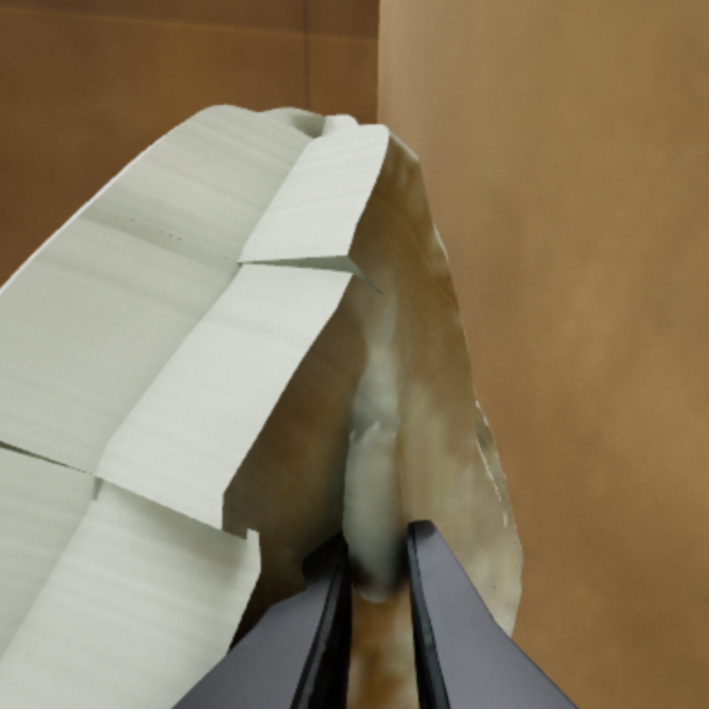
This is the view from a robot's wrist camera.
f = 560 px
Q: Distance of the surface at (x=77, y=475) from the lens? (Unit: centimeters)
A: I'd say 8.3 cm.
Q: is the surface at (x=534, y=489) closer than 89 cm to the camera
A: yes
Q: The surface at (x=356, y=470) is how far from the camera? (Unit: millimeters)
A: About 85 mm.
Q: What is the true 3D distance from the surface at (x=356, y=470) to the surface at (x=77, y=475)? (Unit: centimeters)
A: About 4.0 cm, straight-line.
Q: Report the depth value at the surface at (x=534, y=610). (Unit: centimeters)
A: Its depth is about 46.1 cm.
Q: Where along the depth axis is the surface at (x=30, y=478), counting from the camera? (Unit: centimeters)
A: It's roughly 8.2 cm from the lens.
